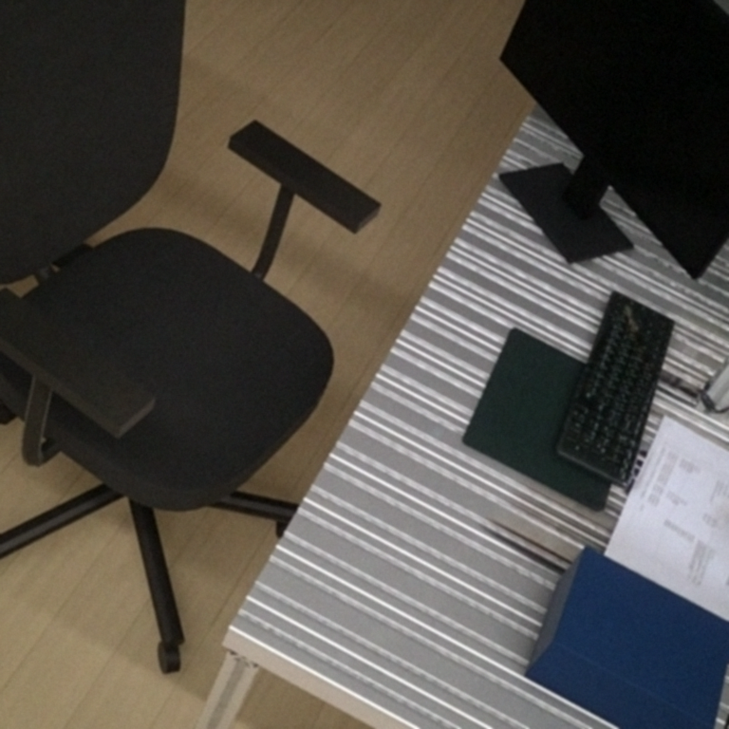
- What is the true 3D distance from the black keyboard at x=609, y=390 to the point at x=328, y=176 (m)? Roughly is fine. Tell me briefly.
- Roughly 0.6 m.
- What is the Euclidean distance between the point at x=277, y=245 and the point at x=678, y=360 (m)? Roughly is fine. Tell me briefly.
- I'd say 0.7 m.
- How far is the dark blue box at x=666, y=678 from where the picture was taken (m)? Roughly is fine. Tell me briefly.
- Roughly 1.4 m.
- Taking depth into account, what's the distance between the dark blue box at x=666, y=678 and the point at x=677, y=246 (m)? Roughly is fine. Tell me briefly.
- Approximately 0.7 m.
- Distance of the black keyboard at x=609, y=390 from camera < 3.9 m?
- yes
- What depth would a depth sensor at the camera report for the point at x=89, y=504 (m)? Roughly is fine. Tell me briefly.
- Close to 2.1 m.
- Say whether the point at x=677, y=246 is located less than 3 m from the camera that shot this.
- yes
